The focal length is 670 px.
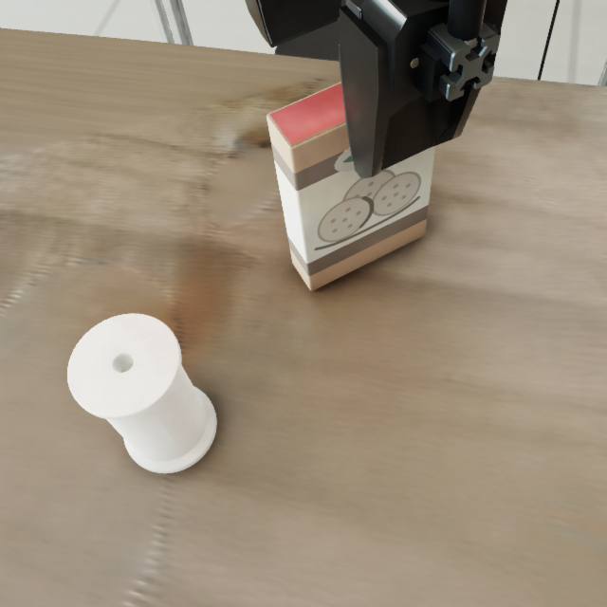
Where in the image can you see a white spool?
[153,390]

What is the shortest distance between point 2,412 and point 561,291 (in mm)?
195

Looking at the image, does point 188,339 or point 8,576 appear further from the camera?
point 188,339

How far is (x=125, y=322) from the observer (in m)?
0.180

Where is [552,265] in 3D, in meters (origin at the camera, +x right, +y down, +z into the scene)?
(0.088, -0.014, 0.236)

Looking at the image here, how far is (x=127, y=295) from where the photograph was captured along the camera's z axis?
0.245 meters

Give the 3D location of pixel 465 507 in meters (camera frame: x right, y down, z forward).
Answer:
(0.048, 0.060, 0.196)

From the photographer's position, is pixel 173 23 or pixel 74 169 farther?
pixel 173 23

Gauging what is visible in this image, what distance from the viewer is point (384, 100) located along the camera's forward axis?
0.130 meters

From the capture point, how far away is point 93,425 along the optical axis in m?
0.220

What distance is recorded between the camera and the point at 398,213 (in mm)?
225

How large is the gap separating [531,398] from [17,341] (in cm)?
17.7

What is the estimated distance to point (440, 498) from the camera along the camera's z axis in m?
0.198

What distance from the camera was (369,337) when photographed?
228 millimetres

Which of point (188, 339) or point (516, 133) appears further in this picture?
point (516, 133)

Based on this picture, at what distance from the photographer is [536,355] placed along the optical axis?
21.9 cm

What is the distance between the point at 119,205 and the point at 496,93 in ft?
0.534

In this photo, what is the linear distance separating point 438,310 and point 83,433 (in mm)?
126
